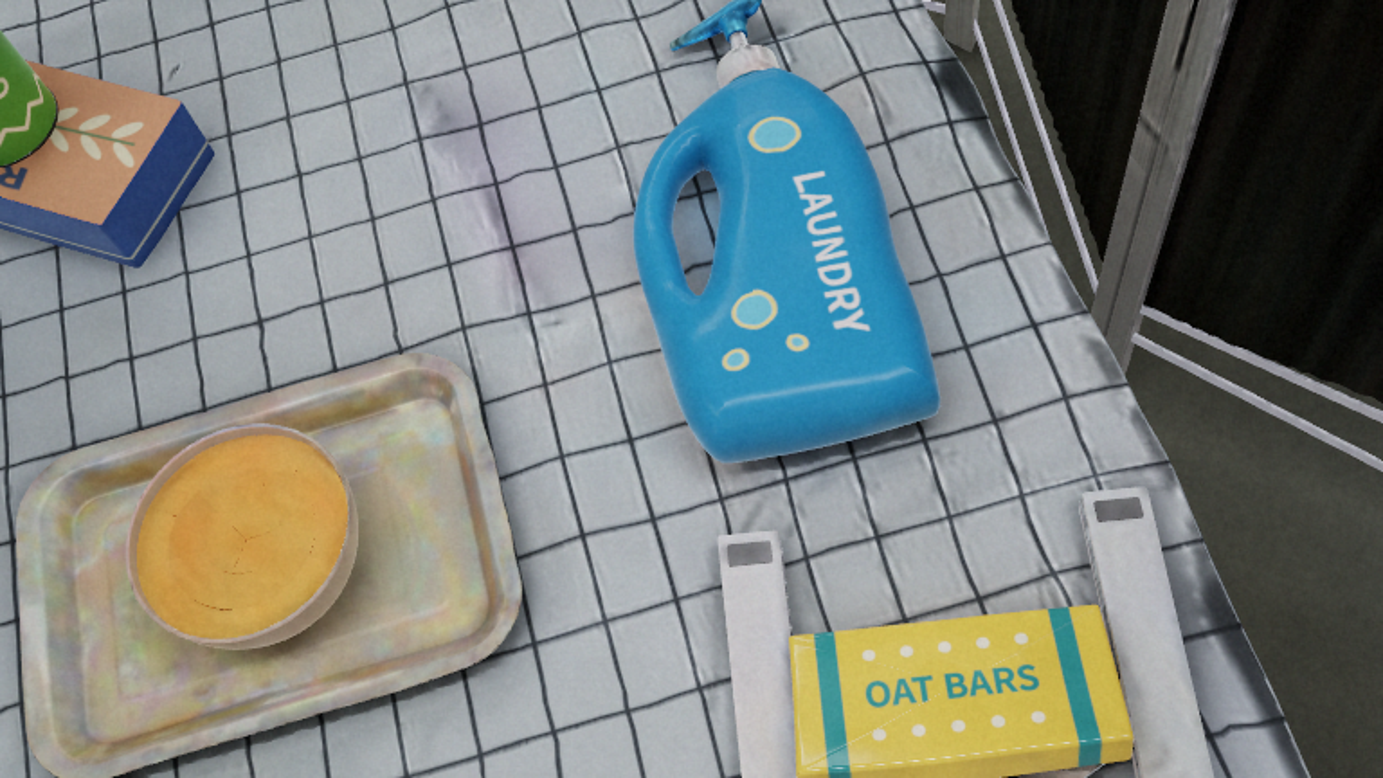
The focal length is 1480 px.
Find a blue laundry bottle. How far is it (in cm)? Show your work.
Position in the image: (829, 298)
Endpoints: (646, 302), (891, 229)
Apparent size = √((891 − 646)² + (302 − 229)²) = 256 px
Real size ≈ 13.5 cm
Distance from the camera = focal length × real size ÷ apparent size = 1480 × 13.5 ÷ 256 = 78.0 cm
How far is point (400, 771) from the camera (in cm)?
73.2
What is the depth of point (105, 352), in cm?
86.3
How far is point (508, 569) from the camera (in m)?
0.75
